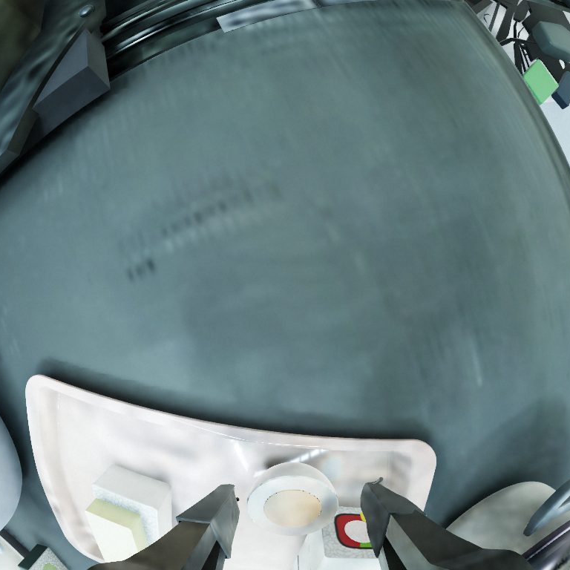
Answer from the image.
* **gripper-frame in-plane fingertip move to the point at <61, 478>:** 14.7 cm to the left / 3.5 cm down
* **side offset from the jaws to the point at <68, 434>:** 13.0 cm to the left
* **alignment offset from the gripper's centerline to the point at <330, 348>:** 1.3 cm to the right / 5.9 cm up
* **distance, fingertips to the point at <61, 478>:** 15.2 cm
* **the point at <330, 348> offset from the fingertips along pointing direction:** 2.2 cm
